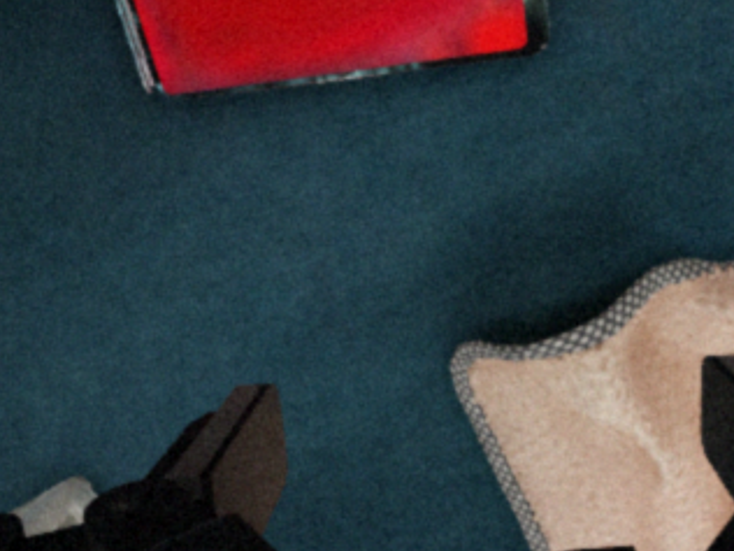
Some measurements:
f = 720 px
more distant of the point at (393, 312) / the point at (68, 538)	the point at (393, 312)
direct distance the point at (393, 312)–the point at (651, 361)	3.6 in
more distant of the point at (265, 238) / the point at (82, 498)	the point at (82, 498)
